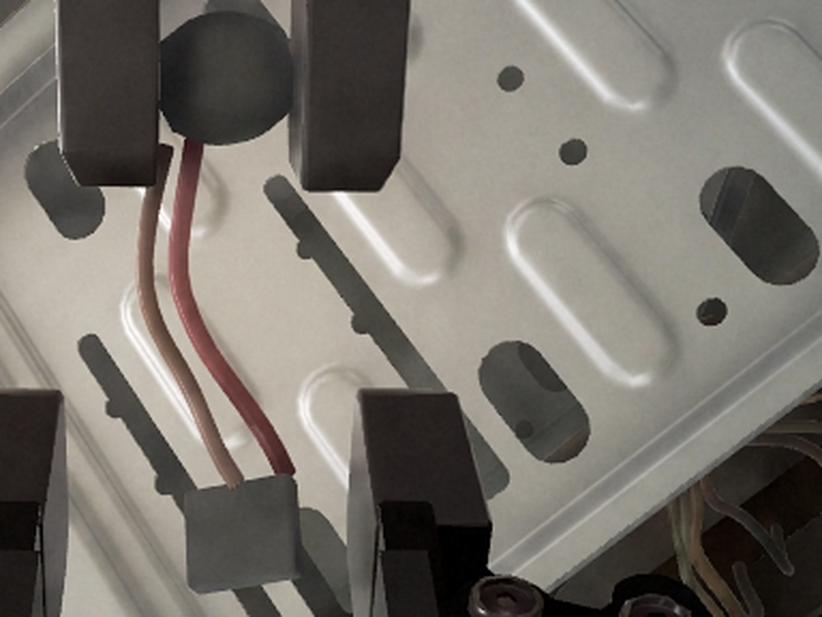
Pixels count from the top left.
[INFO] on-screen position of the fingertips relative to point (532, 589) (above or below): Above
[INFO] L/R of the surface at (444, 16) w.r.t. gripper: Right
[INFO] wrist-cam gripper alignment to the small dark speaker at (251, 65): 0cm right, 3cm up
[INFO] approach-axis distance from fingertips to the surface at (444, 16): 11cm
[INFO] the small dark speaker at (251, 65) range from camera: 14cm
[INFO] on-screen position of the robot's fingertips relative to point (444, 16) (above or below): Below
